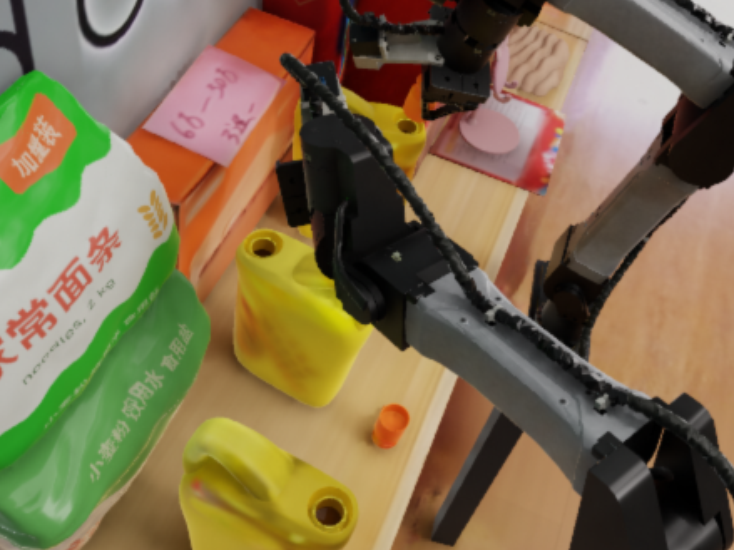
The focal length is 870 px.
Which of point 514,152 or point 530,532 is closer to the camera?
point 514,152

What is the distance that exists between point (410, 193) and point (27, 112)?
12.00 inches

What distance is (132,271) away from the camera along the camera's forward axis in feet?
2.45

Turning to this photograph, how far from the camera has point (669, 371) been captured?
1.97 meters

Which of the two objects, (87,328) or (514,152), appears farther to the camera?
(514,152)

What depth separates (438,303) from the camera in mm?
596

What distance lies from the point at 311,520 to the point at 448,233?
21.34 inches

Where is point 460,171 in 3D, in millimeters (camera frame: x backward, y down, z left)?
(-1266, -152, -138)

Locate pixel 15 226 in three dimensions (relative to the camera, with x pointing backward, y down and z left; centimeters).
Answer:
(-65.4, -3.6, 24.9)

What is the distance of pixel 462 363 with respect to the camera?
596mm

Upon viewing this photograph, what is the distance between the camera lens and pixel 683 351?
2.01 m

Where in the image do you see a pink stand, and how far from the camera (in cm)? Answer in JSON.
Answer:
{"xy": [482, 137], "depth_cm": 130.2}

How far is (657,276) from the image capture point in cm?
213.8

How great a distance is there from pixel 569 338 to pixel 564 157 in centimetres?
136.6

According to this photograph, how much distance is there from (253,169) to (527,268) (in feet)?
3.91

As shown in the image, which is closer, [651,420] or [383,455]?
[651,420]

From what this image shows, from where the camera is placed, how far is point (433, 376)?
105.2 centimetres

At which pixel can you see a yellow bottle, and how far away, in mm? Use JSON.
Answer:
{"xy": [285, 517], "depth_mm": 725}

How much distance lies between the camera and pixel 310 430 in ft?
3.25
